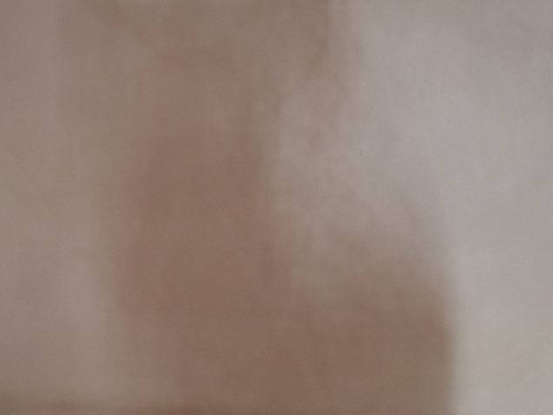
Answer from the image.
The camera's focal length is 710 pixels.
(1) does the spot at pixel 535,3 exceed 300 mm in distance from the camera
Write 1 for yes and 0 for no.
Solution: 0
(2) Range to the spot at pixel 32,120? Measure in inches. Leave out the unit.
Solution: 5.3
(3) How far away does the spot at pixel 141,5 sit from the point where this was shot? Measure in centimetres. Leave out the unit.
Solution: 12.8
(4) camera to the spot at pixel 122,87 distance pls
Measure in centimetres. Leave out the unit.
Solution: 13.1
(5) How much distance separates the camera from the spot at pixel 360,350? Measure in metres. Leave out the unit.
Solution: 0.135
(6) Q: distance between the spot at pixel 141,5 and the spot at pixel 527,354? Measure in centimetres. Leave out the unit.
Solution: 9.6
